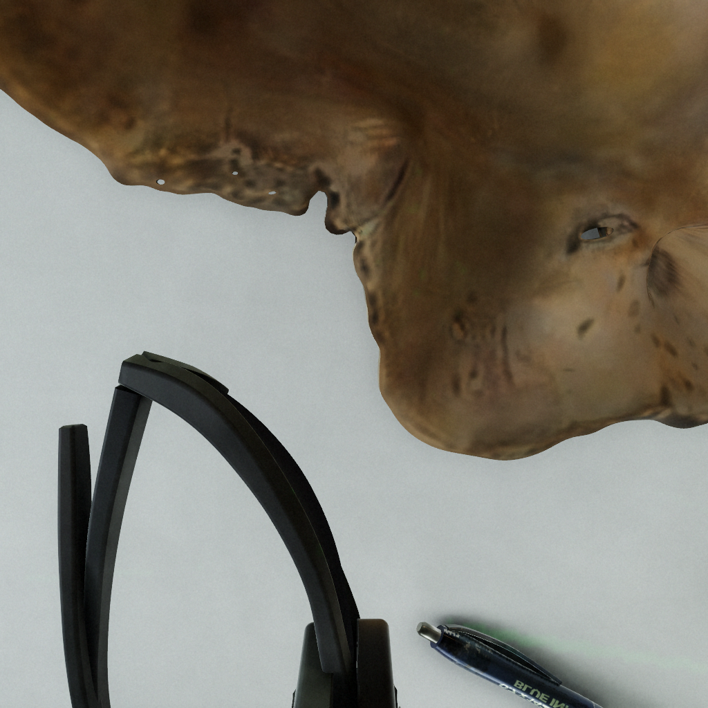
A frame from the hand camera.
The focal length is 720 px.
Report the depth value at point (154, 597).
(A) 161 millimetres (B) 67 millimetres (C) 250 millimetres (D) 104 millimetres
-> (C)
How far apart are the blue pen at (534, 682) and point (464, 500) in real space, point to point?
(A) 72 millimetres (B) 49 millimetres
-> (A)
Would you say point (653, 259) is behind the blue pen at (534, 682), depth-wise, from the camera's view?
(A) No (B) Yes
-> (A)
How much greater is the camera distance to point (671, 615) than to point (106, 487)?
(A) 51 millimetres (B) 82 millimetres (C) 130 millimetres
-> (C)
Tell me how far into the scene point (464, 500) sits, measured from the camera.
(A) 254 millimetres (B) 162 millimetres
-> (A)
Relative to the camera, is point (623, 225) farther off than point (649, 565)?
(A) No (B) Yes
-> (A)
